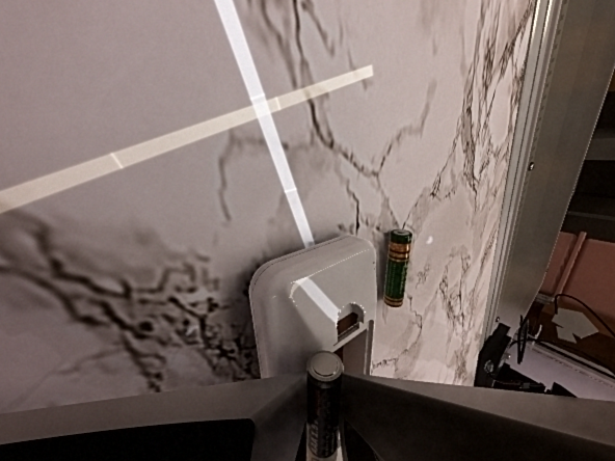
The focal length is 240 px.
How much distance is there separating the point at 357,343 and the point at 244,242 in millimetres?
61

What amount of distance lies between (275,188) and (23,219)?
54 millimetres

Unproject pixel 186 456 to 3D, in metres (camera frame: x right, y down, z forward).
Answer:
(-0.015, 0.028, 0.029)

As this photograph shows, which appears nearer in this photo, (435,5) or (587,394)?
(435,5)

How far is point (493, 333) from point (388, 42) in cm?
52.2

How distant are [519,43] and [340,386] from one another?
0.779 feet

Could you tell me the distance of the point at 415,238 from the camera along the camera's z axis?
0.140m

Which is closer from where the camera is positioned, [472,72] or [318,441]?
[318,441]

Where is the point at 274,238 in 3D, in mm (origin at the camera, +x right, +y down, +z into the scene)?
(-11, 3, 79)

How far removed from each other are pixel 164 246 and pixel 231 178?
0.96 inches

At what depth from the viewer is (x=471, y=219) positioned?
192 millimetres

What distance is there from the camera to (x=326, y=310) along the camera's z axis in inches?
2.82

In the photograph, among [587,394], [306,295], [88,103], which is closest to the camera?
[88,103]

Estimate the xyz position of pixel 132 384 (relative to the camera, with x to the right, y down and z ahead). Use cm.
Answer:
(-4.7, 4.1, 6.3)

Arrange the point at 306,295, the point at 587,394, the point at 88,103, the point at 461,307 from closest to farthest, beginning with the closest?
the point at 88,103, the point at 306,295, the point at 461,307, the point at 587,394

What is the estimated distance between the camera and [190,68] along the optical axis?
54mm

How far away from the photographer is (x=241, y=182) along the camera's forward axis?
67mm

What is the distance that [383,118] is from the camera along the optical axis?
9.7 centimetres

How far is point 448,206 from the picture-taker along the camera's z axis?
158 mm

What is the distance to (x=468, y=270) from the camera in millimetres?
223

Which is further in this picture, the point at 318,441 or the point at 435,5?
the point at 435,5

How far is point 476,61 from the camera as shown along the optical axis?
132mm

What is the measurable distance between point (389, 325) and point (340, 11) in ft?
0.504
